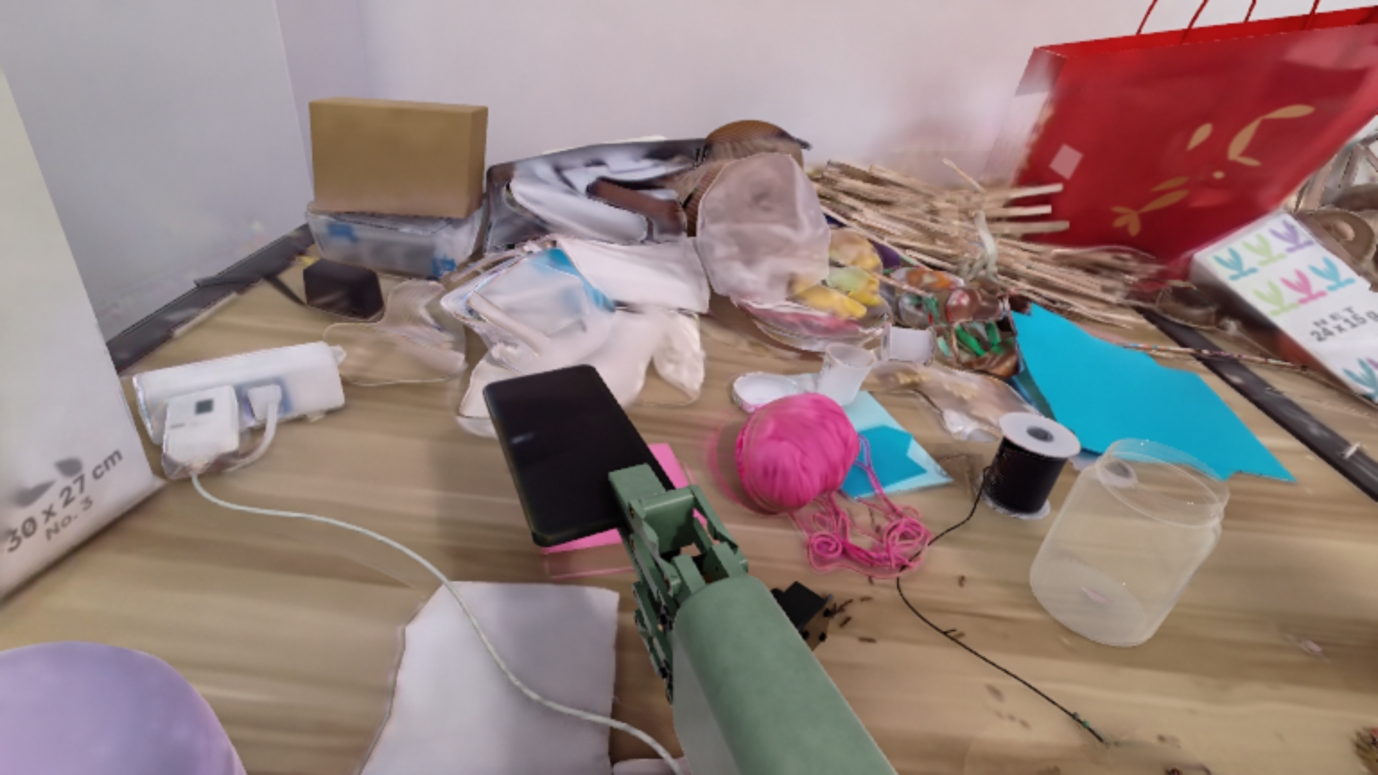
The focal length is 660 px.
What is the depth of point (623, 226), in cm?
79.6
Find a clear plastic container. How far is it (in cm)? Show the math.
Position in the image: (1134, 567)
Opposite edges: (1082, 634), (1178, 450)
Size in pixels = √((1178 − 1082)² + (634 − 450)²) = 208 px
Actual size ≈ 13.2 cm
Distance = focal length × actual size ÷ size in pixels = 660 × 13.2 ÷ 208 = 41.9 cm
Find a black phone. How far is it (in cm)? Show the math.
Position in the image: (567, 447)
Opposite edges: (508, 471), (635, 427)
Size in pixels = √((635 − 508)² + (471 − 427)²) = 134 px
Actual size ≈ 8.0 cm
Distance = focal length × actual size ÷ size in pixels = 660 × 8.0 ÷ 134 = 39.4 cm
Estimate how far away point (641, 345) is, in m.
0.637
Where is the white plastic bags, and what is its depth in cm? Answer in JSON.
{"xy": [619, 287], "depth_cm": 68.6}
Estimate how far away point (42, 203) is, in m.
0.358
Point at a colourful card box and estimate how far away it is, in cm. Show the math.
Position in the image: (1301, 327)
Opposite edges: (1270, 350), (1336, 256)
Size in pixels = √((1336 − 1270)² + (350 − 256)²) = 115 px
Actual size ≈ 14.3 cm
Distance = focal length × actual size ÷ size in pixels = 660 × 14.3 ÷ 115 = 82.1 cm
